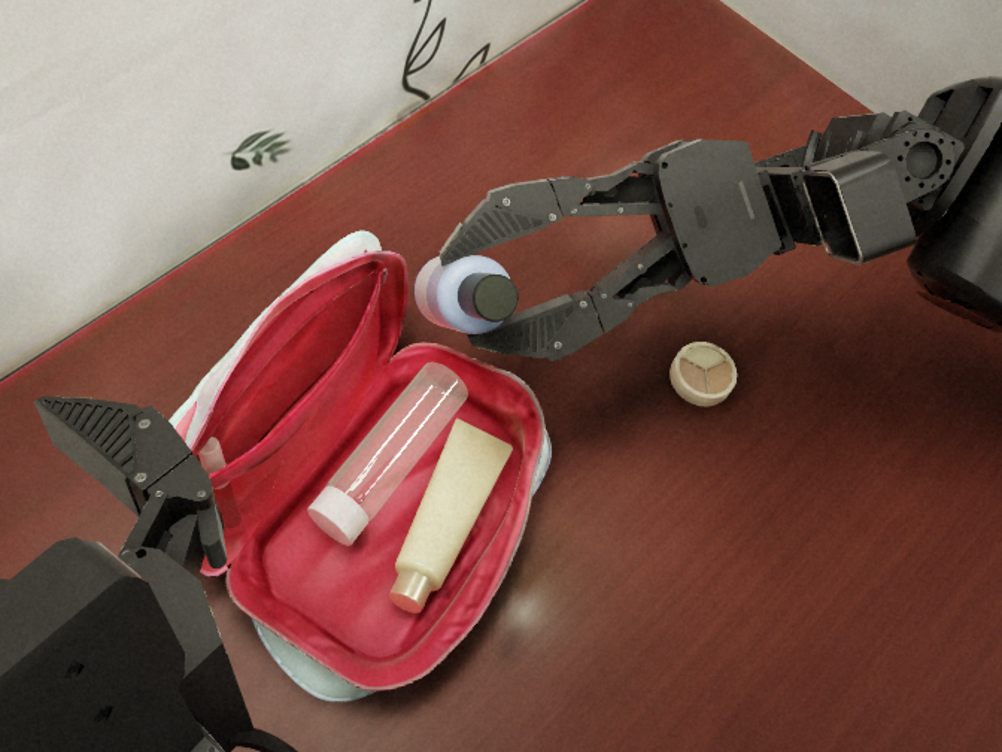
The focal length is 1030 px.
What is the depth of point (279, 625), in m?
0.60
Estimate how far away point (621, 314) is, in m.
0.59
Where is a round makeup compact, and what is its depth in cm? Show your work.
Position in the image: (691, 375)
Edges: (674, 359), (733, 389)
Apparent size = √((733 − 674)² + (389 − 359)²) = 66 px
Real size ≈ 4.5 cm
Depth = focal length × real size / apparent size = 1030 × 4.5 / 66 = 70.2 cm
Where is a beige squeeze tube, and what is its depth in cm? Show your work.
Position in the image: (433, 524)
Edges: (425, 494), (475, 519)
Apparent size = √((475 − 425)² + (519 − 494)²) = 56 px
Real size ≈ 3.6 cm
Depth = focal length × real size / apparent size = 1030 × 3.6 / 56 = 66.2 cm
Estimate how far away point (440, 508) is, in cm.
65.0
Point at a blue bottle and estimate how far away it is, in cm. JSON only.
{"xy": [439, 287], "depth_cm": 58.2}
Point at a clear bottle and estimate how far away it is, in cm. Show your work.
Position in the image: (406, 424)
Edges: (352, 498), (452, 371)
Apparent size = √((452 − 352)² + (498 − 371)²) = 162 px
Real size ≈ 10.8 cm
Depth = focal length × real size / apparent size = 1030 × 10.8 / 162 = 68.7 cm
